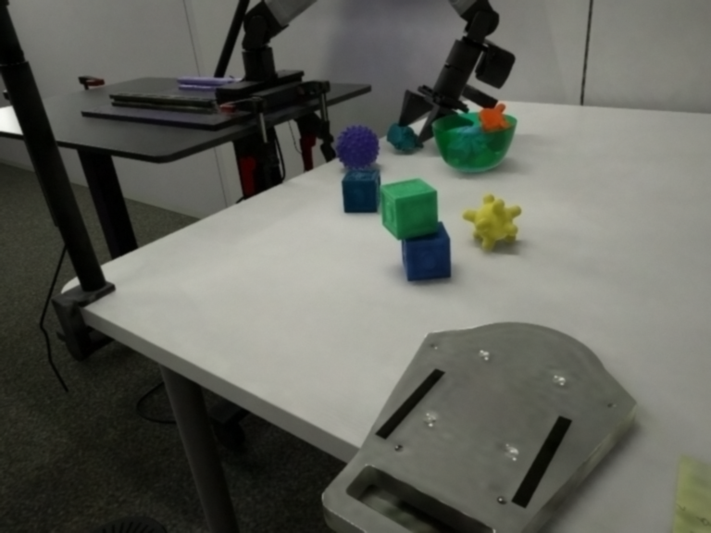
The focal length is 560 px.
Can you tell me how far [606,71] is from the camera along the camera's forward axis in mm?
1334

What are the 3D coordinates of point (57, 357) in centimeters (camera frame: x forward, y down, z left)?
(173.1, 28.1, 91.6)

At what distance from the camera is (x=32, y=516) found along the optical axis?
1206mm

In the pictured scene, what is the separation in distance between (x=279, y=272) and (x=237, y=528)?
527mm

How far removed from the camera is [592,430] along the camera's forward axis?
1.401 ft

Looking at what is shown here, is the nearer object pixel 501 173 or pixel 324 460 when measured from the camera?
pixel 501 173

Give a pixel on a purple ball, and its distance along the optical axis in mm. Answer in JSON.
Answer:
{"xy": [360, 147], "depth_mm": 1041}

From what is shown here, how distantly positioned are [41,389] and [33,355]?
0.657 feet

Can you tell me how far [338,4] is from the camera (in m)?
1.710

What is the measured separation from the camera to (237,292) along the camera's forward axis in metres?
0.703

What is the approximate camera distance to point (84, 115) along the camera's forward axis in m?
1.271

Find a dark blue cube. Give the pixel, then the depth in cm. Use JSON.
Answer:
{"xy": [358, 188], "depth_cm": 88.3}

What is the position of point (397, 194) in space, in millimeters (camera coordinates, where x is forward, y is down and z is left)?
(664, -85, -50)

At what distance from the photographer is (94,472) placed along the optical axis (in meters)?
1.303

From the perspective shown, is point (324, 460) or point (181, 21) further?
point (181, 21)

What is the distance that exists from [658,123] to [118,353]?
5.180 ft

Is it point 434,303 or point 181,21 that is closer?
point 434,303

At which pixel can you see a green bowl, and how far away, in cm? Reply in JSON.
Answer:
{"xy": [476, 154], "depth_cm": 97.6}

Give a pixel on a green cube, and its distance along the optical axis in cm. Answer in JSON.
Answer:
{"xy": [404, 201], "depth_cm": 65.2}

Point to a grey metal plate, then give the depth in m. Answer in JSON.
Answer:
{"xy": [482, 440], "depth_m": 0.427}

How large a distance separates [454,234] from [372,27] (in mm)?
1099

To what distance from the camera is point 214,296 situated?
700 millimetres
